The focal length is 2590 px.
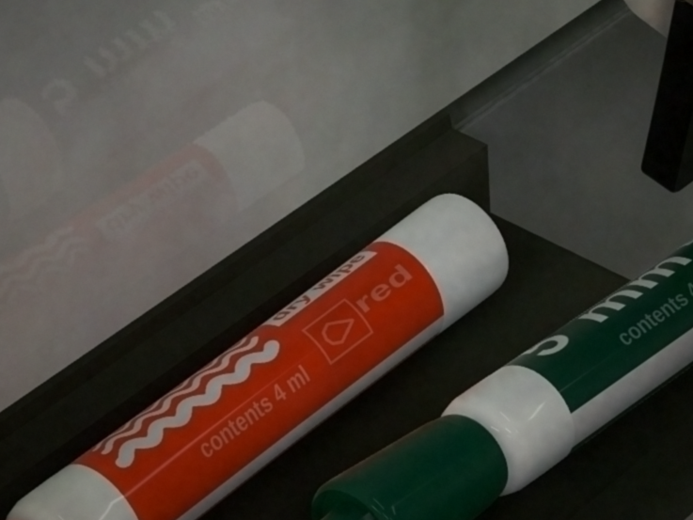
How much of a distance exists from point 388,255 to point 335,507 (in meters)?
0.05

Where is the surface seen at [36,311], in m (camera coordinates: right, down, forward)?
(-0.045, 0.008, 0.379)

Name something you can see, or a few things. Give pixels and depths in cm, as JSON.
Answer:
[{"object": "pen", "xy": [572, 380], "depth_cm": 37.6}, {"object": "red marker", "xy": [104, 495], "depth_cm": 36.3}]

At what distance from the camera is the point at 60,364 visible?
388 mm

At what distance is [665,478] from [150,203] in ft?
0.28

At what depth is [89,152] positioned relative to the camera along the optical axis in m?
0.37

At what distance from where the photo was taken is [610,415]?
0.38m

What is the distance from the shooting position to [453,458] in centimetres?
36.4

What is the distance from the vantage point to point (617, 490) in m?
0.36

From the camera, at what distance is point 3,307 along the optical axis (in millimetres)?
373

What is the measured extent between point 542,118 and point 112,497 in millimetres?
130

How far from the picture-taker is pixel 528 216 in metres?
0.47

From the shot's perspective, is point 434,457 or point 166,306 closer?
point 434,457

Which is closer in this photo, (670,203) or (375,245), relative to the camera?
(375,245)

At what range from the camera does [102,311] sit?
39.0 centimetres

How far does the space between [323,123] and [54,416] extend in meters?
0.07

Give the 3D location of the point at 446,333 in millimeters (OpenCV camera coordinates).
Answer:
(16, 12, 415)

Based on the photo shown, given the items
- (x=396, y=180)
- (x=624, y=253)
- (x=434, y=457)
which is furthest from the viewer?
(x=624, y=253)
